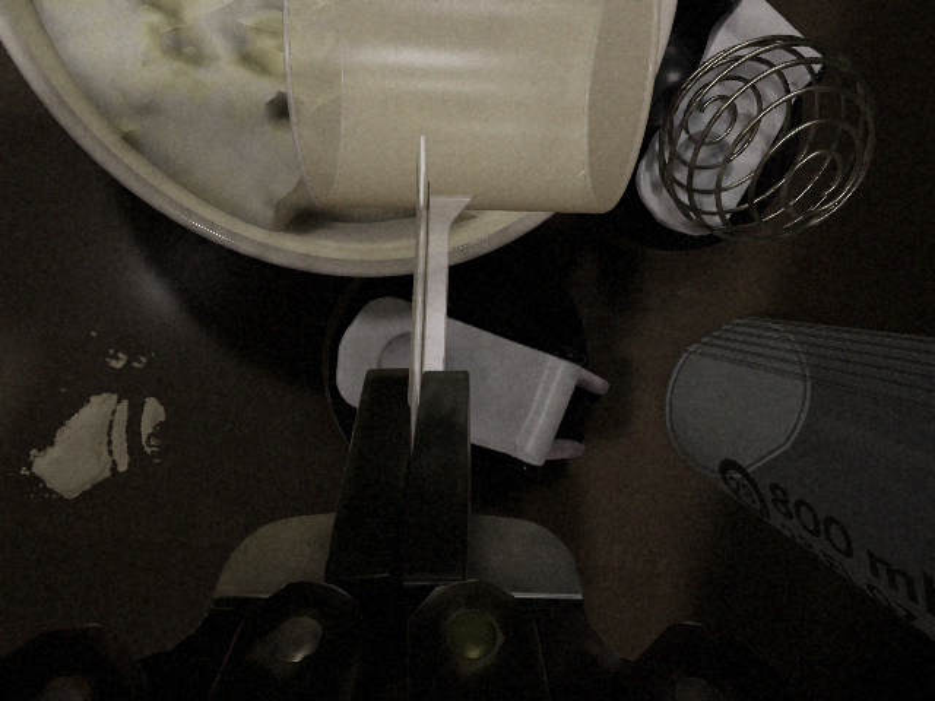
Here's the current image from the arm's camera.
Input: Determine whether the white bowl near (27,53) is within 60 mm of the end-effector fingertips.
Output: No
Input: Is the silver wire ball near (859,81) found on the right side of the jaws from the camera's view?
Output: Yes
Input: How far in front of the tool tip does the silver wire ball sit along the tool axis, ignoring sideways offset? Use millimetres.
Output: The silver wire ball is 84 mm ahead.
